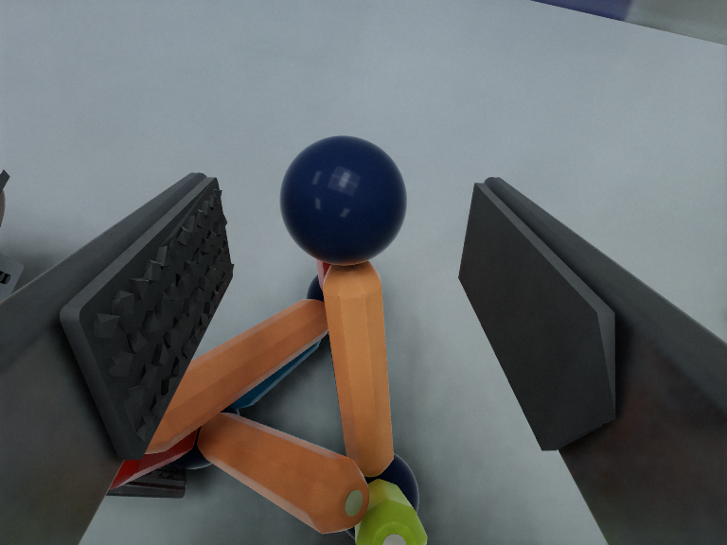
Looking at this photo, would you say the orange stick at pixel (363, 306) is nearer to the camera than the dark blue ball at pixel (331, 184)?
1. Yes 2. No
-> 2.
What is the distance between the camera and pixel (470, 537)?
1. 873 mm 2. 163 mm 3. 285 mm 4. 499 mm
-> 2.
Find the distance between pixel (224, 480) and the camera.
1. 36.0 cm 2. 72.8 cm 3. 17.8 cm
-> 3.
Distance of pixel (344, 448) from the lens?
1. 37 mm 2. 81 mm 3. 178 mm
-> 3.
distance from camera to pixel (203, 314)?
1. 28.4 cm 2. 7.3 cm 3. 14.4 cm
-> 2.
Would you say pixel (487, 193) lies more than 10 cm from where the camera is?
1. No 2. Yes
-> 1.
